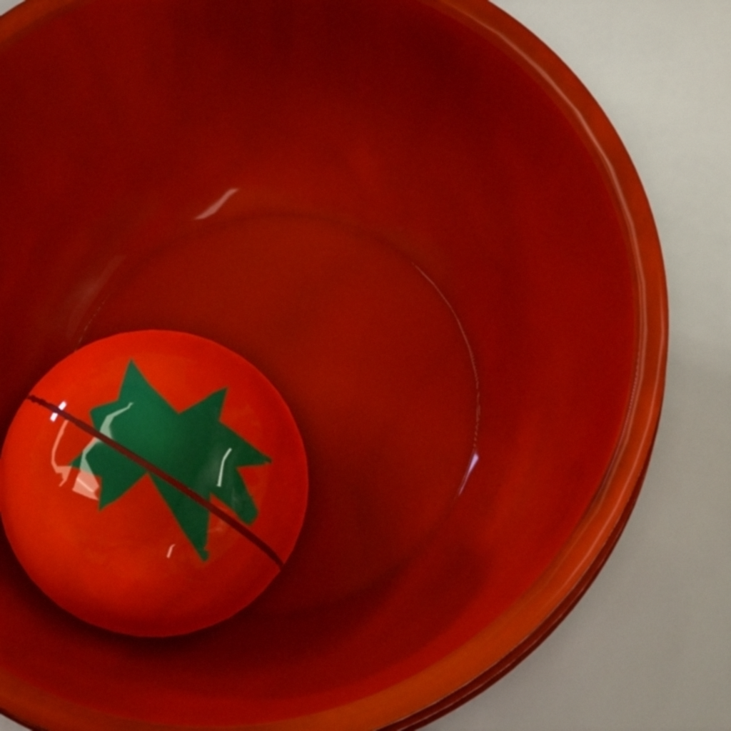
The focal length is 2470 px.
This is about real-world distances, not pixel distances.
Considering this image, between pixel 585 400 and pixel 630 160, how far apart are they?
0.153ft

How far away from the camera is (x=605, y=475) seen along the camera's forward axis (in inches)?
17.33

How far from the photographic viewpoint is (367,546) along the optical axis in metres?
0.494

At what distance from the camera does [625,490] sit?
438mm

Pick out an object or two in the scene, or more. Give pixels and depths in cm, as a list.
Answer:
- toy tomato [155, 505]: 45.3 cm

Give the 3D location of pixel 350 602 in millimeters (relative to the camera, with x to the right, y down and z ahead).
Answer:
(-3, 47, 490)

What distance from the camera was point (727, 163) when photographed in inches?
21.40

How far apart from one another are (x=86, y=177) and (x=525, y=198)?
9.2cm

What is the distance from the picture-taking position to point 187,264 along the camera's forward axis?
0.519 metres

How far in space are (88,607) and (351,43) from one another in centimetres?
12.4

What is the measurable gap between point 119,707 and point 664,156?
0.184m

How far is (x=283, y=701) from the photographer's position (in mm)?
455

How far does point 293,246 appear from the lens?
1.698ft

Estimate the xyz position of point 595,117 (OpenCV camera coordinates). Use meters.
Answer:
(0.043, -0.047, 0.463)

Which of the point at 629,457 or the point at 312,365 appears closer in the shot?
the point at 629,457

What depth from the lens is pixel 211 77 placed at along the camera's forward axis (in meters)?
0.505

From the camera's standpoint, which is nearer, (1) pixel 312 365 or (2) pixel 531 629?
(2) pixel 531 629
